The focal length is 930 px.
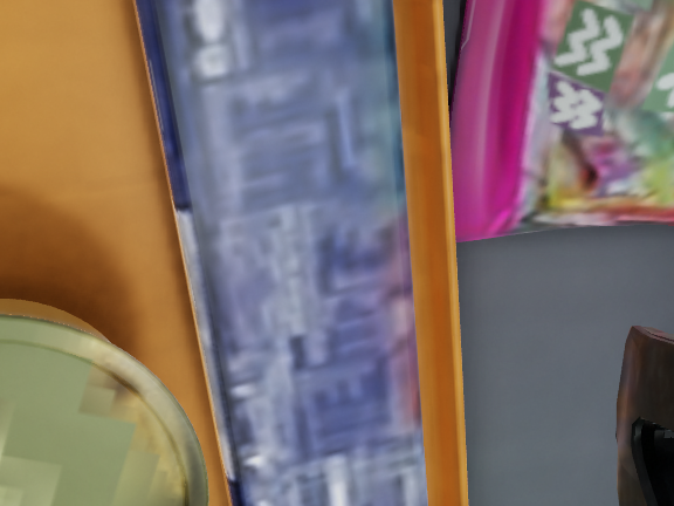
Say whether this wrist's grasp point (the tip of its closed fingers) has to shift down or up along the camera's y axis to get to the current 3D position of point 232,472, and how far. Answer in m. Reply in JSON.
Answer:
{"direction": "down", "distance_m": 0.058}

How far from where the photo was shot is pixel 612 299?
359mm

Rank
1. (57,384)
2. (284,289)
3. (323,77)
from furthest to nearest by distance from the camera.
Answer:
(284,289)
(323,77)
(57,384)

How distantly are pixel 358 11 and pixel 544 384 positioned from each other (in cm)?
17.6

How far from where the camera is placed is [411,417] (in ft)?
1.039

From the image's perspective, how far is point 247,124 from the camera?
0.264 m

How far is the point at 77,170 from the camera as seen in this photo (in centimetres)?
28.4

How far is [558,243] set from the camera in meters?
0.343

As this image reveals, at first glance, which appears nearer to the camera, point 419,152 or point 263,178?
point 263,178

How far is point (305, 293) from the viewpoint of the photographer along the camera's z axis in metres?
0.289

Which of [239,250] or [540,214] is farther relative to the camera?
[540,214]

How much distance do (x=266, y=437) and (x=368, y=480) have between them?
0.042 metres

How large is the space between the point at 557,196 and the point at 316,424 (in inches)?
4.42

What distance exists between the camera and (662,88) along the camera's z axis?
0.295 meters

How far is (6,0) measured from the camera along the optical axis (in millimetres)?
260

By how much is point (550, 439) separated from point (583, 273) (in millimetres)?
73

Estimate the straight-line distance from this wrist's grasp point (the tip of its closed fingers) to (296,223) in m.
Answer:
0.172

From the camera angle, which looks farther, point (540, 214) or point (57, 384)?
point (540, 214)

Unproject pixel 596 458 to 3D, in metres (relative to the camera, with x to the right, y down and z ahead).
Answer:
(0.107, 0.084, 0.387)

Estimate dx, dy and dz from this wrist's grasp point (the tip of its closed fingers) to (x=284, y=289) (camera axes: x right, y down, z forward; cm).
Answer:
(-1.1, -0.4, 17.7)

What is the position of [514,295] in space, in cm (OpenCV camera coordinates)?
(6.5, 1.6, 34.7)

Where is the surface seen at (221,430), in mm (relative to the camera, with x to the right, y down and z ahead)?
(-37, 58, 301)

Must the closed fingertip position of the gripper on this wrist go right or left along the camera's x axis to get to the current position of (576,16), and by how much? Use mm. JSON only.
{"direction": "right", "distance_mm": 79}

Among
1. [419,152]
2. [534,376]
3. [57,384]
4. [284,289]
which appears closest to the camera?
[57,384]

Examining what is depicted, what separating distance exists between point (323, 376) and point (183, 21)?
4.76 inches

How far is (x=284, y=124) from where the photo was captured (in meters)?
0.267

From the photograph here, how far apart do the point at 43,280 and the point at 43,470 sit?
74 mm
